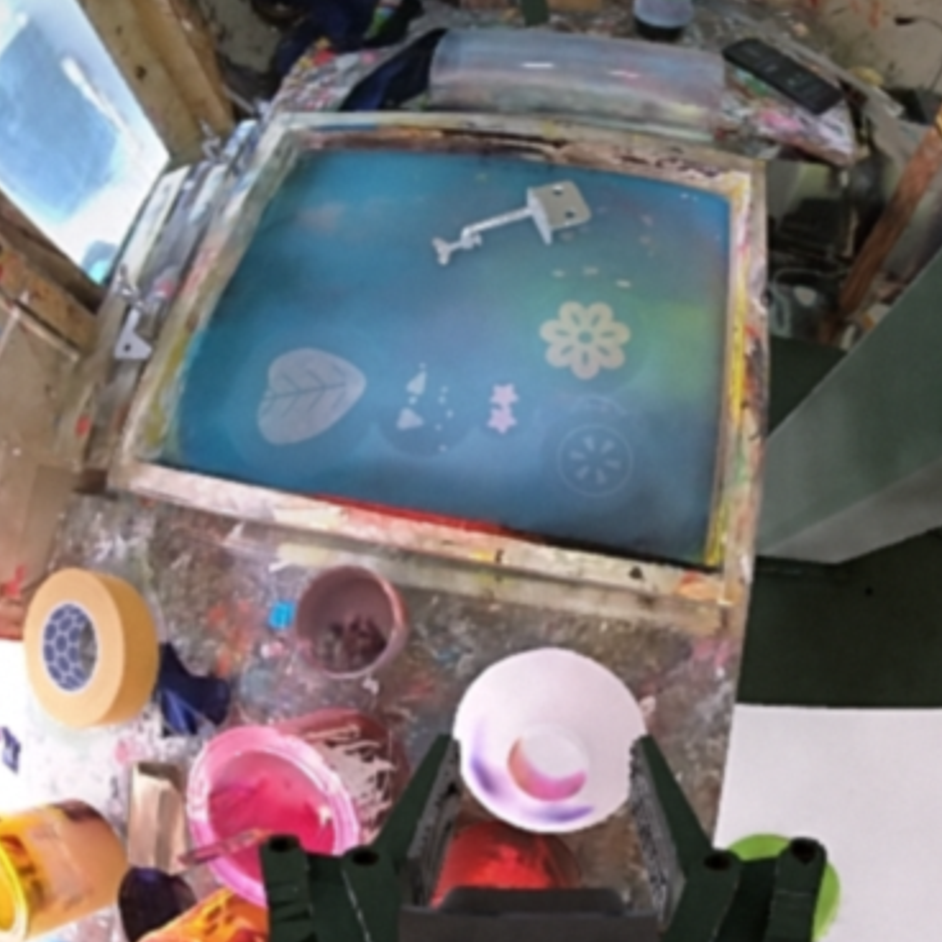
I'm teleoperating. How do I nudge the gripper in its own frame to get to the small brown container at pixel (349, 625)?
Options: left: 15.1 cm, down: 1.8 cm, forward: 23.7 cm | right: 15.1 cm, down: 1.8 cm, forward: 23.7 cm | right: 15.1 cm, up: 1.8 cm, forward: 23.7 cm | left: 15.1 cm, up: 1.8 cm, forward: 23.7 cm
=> left: 15.1 cm, down: 1.8 cm, forward: 23.7 cm
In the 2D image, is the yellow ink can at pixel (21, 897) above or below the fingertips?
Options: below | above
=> below
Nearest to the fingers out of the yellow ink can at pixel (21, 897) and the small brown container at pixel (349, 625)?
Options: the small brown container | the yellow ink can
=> the small brown container
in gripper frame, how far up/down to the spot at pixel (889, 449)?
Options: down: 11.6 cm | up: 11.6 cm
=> up: 11.6 cm
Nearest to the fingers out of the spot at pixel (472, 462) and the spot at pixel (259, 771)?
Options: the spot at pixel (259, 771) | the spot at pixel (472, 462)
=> the spot at pixel (259, 771)
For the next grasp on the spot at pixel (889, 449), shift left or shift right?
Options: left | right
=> right
